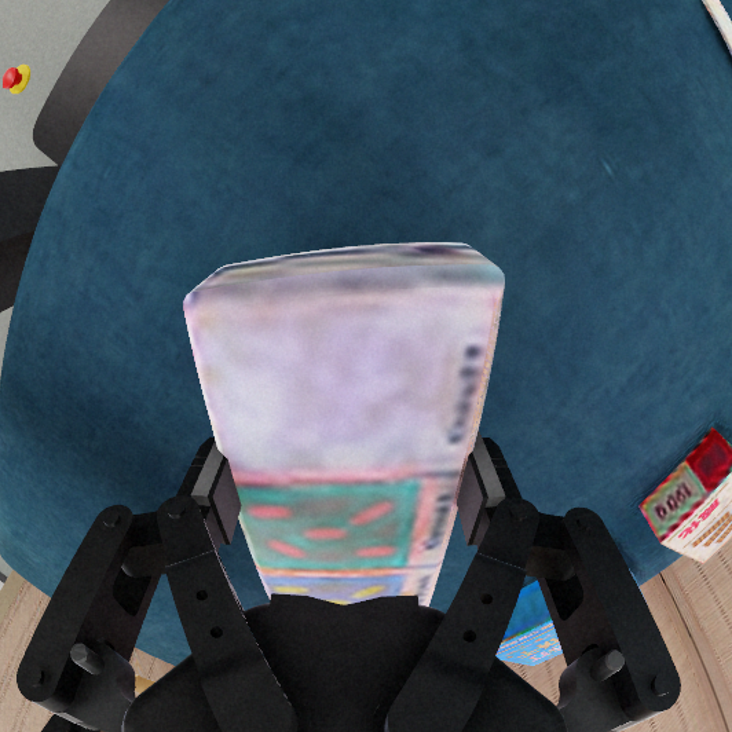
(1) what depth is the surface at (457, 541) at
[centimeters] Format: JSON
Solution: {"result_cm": 28.1}
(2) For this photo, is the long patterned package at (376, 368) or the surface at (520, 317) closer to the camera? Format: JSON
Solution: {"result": "long patterned package at (376, 368)"}
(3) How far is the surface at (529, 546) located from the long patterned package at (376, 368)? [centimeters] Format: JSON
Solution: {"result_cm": 5.7}
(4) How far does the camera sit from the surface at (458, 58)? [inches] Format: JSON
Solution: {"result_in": 5.3}
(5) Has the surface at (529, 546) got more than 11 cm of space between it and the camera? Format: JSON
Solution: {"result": false}
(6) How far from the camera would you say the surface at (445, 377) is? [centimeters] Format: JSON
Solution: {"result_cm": 9.3}
